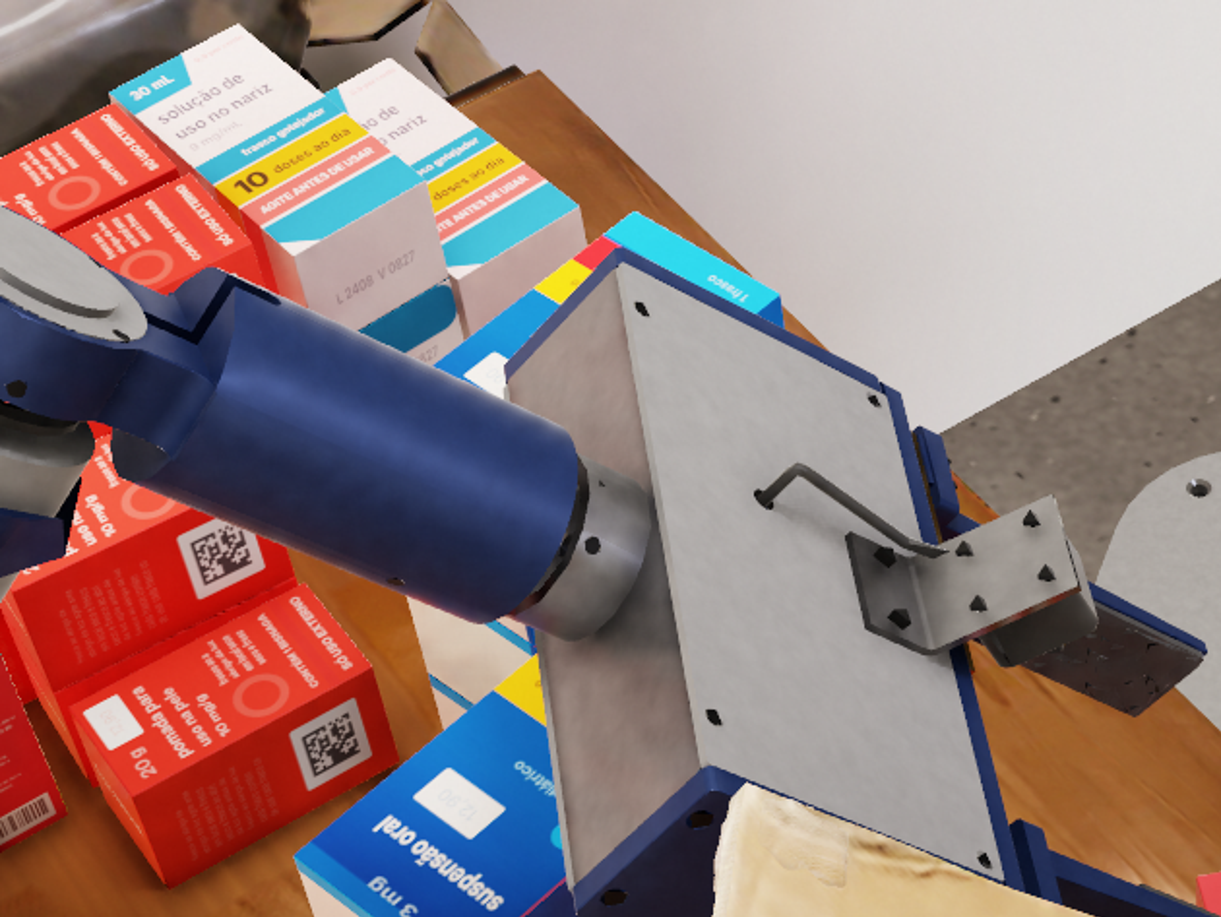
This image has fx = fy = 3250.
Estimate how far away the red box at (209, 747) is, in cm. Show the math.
Real span ≈ 8.6 cm
Edges: (108, 804), (368, 660)
Span in the image = √((368 − 108)² + (804 − 660)²) = 297 px
Depth = focal length × real span / span in the image = 3250 × 8.6 / 297 = 94.1 cm
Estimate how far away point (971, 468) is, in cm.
211.2
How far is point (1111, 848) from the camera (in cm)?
93.8
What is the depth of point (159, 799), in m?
0.918
